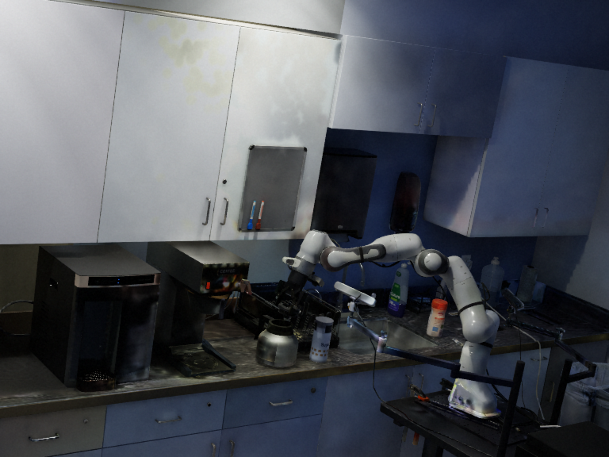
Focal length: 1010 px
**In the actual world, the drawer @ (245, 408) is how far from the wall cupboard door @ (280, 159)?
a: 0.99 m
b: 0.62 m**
a

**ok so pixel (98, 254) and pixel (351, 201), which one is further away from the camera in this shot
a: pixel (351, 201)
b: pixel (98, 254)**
a

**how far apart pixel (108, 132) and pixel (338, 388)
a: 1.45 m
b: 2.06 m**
a

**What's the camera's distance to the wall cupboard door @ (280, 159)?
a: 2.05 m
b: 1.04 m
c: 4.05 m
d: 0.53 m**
c

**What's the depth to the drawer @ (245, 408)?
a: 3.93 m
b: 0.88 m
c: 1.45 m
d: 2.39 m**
a

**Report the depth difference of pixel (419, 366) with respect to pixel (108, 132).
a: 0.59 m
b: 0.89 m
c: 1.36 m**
b

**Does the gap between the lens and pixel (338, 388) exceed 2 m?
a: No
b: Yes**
b

